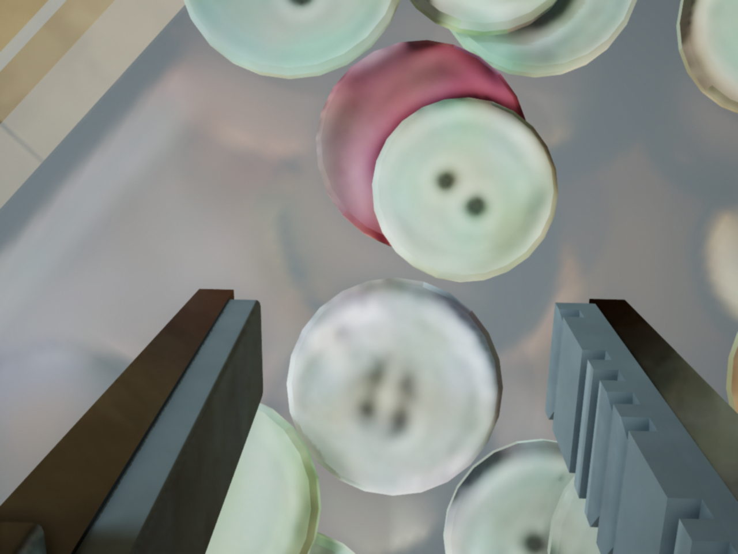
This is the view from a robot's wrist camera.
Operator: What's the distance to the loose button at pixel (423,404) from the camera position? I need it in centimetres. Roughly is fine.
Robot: 9 centimetres
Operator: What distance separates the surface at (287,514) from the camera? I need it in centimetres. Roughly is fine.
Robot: 9 centimetres
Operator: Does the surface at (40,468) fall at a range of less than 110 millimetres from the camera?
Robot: yes
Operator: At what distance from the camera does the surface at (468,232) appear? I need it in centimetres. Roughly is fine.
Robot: 9 centimetres
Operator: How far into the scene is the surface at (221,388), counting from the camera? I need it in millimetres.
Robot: 62 millimetres
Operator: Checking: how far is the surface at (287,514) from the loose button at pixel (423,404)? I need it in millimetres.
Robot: 20 millimetres
